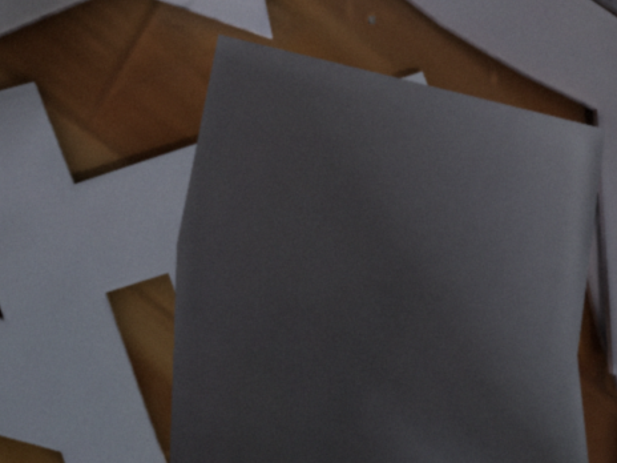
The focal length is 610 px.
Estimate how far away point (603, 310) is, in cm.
26.1
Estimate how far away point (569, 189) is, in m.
0.079
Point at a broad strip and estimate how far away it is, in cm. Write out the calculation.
Location: (366, 308)
Opposite edges: (173, 349), (578, 349)
Size in pixels = 578 - 173 = 405 px
True size: about 5.3 cm
Distance = focal length * true size / size in pixels = 610 * 5.3 / 405 = 8.0 cm
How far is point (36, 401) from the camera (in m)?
0.215
